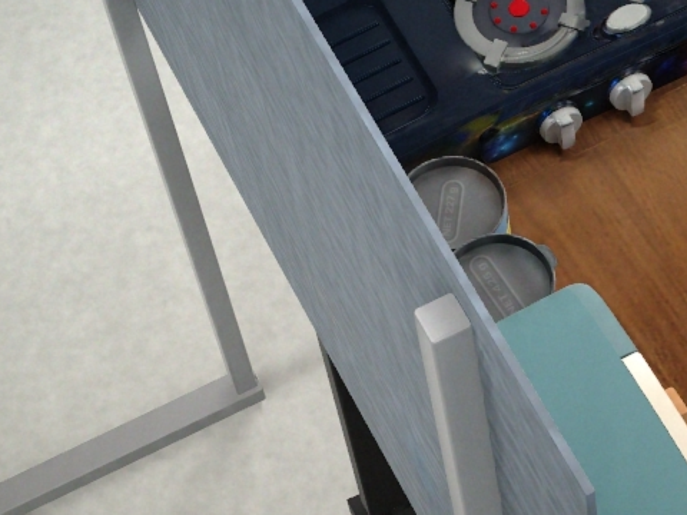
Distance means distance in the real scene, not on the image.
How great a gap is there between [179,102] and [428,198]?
98.3 cm

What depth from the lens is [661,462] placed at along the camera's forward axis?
135.1 cm

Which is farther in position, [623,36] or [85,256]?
[85,256]

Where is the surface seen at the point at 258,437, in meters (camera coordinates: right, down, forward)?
(-0.075, 0.158, 2.331)

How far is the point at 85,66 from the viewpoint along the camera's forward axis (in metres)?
2.561

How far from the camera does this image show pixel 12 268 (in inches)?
96.57

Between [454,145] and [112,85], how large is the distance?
0.990m

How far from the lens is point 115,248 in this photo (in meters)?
2.450

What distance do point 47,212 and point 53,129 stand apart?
0.306ft

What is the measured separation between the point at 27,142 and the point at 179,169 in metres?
0.528

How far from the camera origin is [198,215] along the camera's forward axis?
2087mm

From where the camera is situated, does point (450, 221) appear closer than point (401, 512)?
Yes

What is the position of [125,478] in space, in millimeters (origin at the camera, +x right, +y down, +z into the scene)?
(-191, 194, 2326)

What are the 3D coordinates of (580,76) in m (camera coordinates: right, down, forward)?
(0.144, -0.110, 1.611)

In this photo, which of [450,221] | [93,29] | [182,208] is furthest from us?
[93,29]

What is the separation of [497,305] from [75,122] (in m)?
1.098

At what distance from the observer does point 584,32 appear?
162.2cm

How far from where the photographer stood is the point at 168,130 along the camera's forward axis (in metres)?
1.982

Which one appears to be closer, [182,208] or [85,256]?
[182,208]

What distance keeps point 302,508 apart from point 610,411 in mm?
947

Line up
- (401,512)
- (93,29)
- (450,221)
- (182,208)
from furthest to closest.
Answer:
(93,29)
(401,512)
(182,208)
(450,221)

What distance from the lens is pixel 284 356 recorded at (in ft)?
7.773

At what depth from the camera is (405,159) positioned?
1596mm
